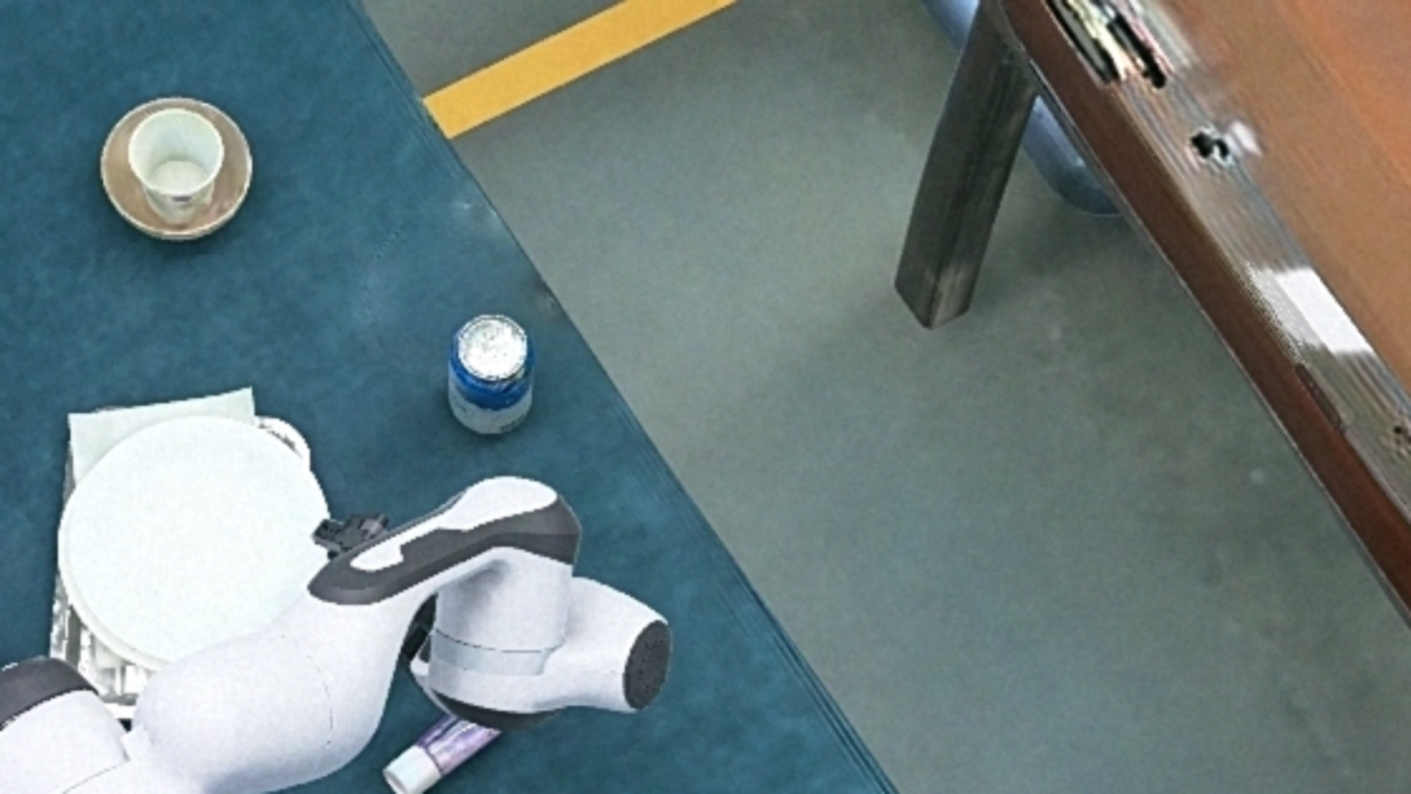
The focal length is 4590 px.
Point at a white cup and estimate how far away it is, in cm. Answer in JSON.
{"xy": [180, 187], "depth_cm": 374.1}
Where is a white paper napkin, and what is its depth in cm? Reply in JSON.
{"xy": [91, 447], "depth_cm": 366.2}
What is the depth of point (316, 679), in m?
3.136
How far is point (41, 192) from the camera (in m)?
3.737
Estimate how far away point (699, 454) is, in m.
4.584
